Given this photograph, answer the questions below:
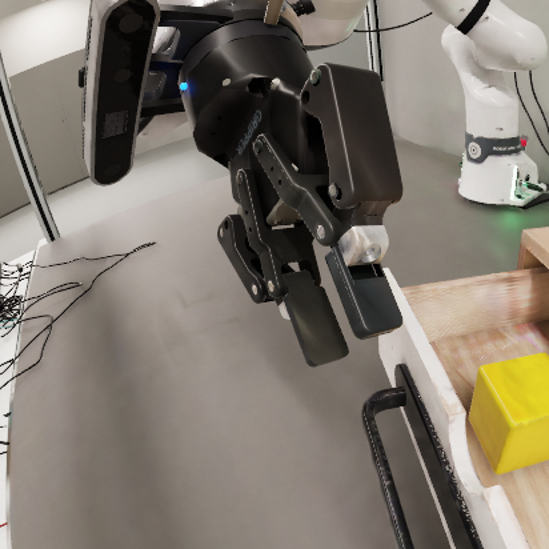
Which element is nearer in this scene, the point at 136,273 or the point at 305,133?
the point at 305,133

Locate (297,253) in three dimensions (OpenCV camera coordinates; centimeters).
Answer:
(1.1, -1.0, 21.5)

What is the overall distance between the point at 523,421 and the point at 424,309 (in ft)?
0.438

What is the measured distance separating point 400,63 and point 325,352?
1.333 m

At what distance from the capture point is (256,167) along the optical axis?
0.213 metres

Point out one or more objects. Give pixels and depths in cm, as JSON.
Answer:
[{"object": "yellow block", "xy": [528, 391], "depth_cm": 20.1}]

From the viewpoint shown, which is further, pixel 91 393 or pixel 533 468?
pixel 91 393

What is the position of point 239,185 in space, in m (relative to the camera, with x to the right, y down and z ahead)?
(-0.018, -0.045, 0.218)

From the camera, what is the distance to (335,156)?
0.154m

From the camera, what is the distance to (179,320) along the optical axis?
65.1cm

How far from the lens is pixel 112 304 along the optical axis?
2.438 feet

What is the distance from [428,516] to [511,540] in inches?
8.74

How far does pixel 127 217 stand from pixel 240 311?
0.667 metres

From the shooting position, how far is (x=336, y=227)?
164 millimetres

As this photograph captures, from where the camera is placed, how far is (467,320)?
0.317 m

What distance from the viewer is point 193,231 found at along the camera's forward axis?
95.4 centimetres

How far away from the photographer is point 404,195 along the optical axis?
930mm

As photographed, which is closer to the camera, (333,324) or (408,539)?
(408,539)
